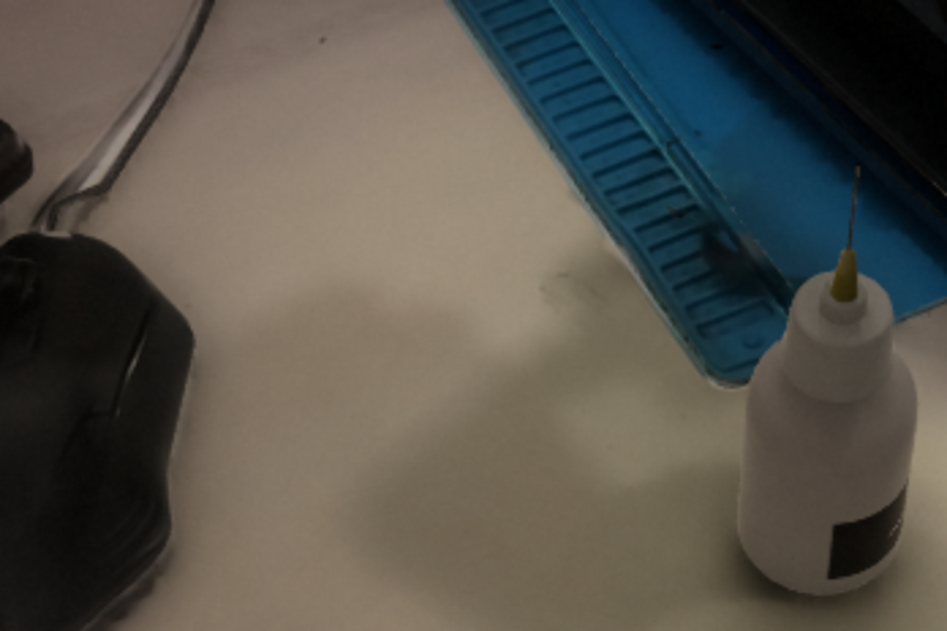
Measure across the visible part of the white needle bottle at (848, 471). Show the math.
Physical size ≈ 3.5 cm
Edges: (742, 459), (908, 479)
Size in pixels = √((908 - 742)² + (479 - 459)²) = 167 px
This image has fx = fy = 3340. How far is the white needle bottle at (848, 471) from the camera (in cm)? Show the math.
Distance from the camera = focal length · physical size / size in pixels = 3340 · 3.5 / 167 = 70.0 cm
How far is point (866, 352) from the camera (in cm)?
66.8
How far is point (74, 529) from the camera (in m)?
0.710
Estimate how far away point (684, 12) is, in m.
0.829
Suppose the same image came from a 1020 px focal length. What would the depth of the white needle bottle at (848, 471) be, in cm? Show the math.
Distance from the camera = focal length · physical size / size in pixels = 1020 · 3.5 / 167 = 21.4 cm
